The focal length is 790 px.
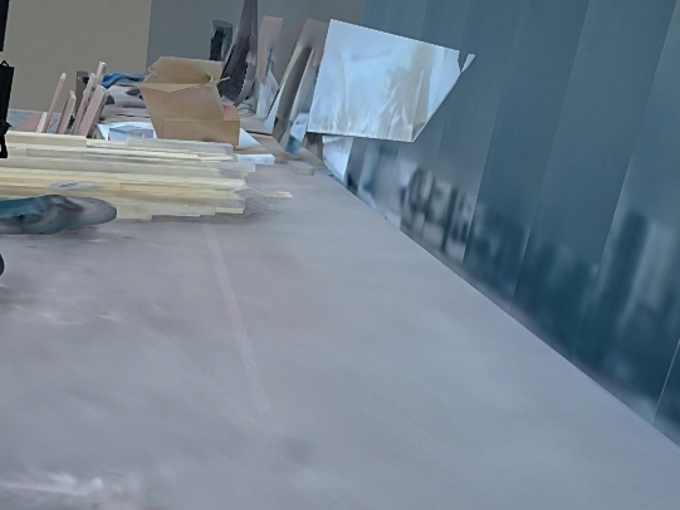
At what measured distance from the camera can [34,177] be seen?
1585 mm

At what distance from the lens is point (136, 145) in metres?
1.948

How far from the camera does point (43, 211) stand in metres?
1.472

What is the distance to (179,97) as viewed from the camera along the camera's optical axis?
224.7 centimetres

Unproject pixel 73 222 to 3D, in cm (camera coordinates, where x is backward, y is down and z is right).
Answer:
(-151.6, -6.4, -52.7)

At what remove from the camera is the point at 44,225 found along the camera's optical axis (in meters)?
1.478

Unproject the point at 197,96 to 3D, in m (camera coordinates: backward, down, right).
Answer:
(-2.270, -0.466, -0.418)

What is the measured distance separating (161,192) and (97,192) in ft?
0.485

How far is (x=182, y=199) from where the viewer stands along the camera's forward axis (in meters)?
1.708

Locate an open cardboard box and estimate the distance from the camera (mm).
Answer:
[180, 104], 2259 mm

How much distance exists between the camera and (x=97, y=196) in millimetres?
1630

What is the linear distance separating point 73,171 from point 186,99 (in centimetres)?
64.2

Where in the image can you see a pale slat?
[44, 151]

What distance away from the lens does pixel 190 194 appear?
5.729 feet
